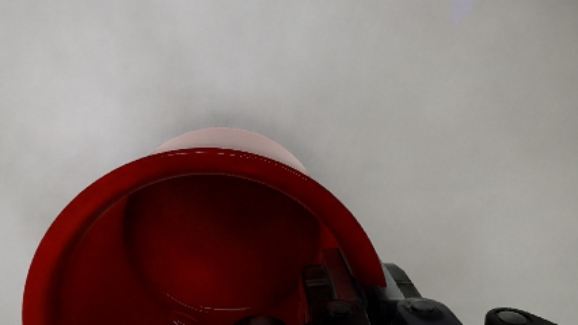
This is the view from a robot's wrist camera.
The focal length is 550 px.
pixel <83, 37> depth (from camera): 21.5 cm.
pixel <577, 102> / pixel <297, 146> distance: 11.9 cm.
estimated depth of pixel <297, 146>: 23.0 cm.
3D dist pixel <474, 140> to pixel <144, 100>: 13.9 cm.
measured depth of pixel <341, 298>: 13.1 cm.
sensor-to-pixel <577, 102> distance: 23.6 cm.
